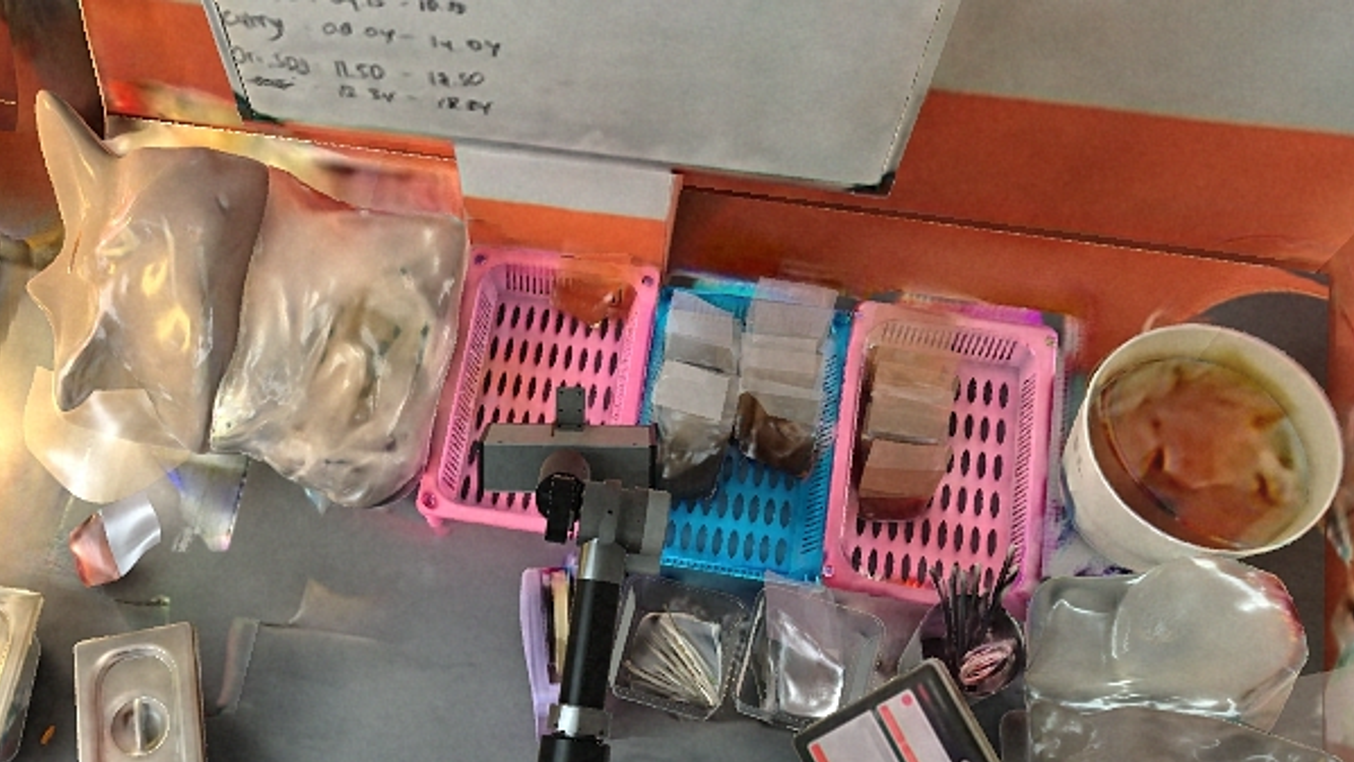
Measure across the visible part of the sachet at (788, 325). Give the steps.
Real size ~ 7.5 cm
Endpoints: (755, 320), (829, 332)
Size in the image = sqrt((829 - 755)**2 + (332 - 320)**2) = 75 px
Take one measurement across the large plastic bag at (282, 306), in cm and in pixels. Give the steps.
Real size ~ 44.3 cm
Endpoints: (29, 295), (458, 315)
Size in the image = sqrt((458 - 29)**2 + (315 - 295)**2) = 429 px
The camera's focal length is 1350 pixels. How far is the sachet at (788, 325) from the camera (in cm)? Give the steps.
Distance = focal length * real size / size in the image = 1350 * 7.5 / 75 = 135.0 cm
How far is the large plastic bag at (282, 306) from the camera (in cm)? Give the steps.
Distance = focal length * real size / size in the image = 1350 * 44.3 / 429 = 139.4 cm
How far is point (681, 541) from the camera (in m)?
1.358
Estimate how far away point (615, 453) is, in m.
1.148
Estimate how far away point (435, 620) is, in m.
1.346
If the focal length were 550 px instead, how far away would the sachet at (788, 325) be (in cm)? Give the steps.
Distance = focal length * real size / size in the image = 550 * 7.5 / 75 = 55.0 cm
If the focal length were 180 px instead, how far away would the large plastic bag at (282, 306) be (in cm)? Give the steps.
Distance = focal length * real size / size in the image = 180 * 44.3 / 429 = 18.6 cm
